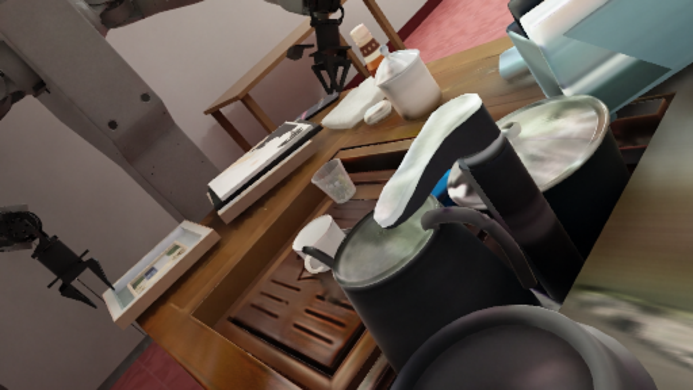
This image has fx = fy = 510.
Measured in 3D, the distance from the black electric kettle seen at (473, 133) to the white lidded mug seen at (412, 91) is 49.8 centimetres.
In the real scene, the surface at (501, 275) and the surface at (133, 313) are separated by 80.3 centimetres, point to point.
The black electric kettle seen at (473, 133) is at a depth of 39.0 centimetres.
In camera coordinates, the white lidded mug seen at (412, 91) has a depth of 87.2 centimetres.
Of the surface at (160, 199) and the surface at (27, 7), the shallower in depth is the surface at (27, 7).
The Euclidean distance from the surface at (390, 267) to the surface at (8, 67) measures 136.8 centimetres.
The distance between the lens and the surface at (16, 209) is 103.6 centimetres.
